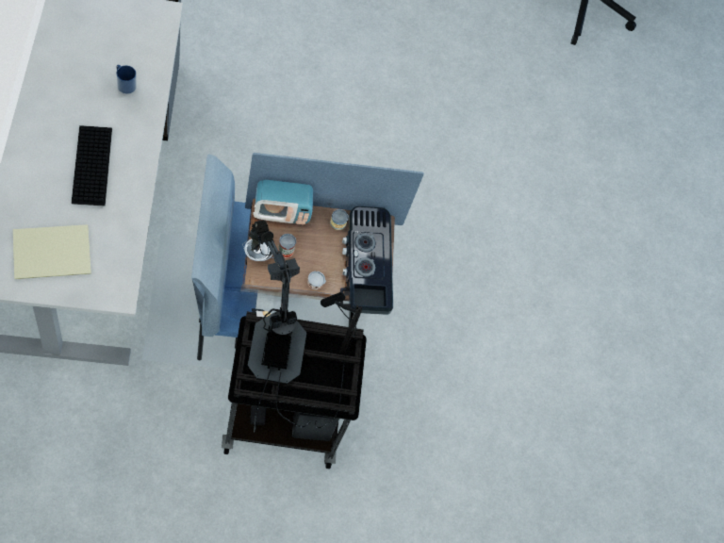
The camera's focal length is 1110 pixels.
distance camera to the computer keyboard at pixel (90,184) = 14.4 feet
camera depth of the teal toy microwave at pixel (277,205) = 14.2 feet
lens-to-blue mug at pixel (130,77) distance = 15.2 feet
range to the dark toy stove at pixel (375,287) = 14.3 feet
